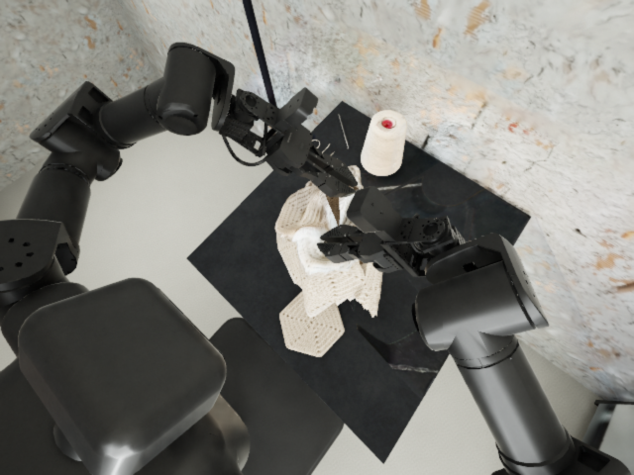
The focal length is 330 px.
Input: What distance separates the black pipe @ [268, 89] from the camera in cm? Answer in a sentence.
Output: Relative to the camera, the black pipe @ [268, 89] sits at a depth of 111.4 cm.
Input: So how far away from us is the cream cord spool @ [385, 136] in this picture in cm? Answer in a sentence.
Output: As far as I can tell, the cream cord spool @ [385, 136] is 86.7 cm from the camera.
Input: I want to know how far the spot at [161, 129] is from the camera. Use cm. Answer in a sentence.
Output: From where the picture was taken, the spot at [161, 129] is about 56.3 cm away.
Input: Which sits closer to the camera, the spot at [145, 132] or the spot at [14, 232], in this frame? Answer in a sentence.
Output: Looking at the spot at [145, 132] and the spot at [14, 232], what sits nearer the lens is the spot at [14, 232].
Input: Given the spot at [183, 205] and the spot at [109, 363], return the one closer to the camera. Answer in a sentence.
Output: Between the spot at [109, 363] and the spot at [183, 205], the nearer to the camera turns out to be the spot at [109, 363].
Input: Is the camera more than 400 cm away from the spot at [107, 230]?
Output: No.
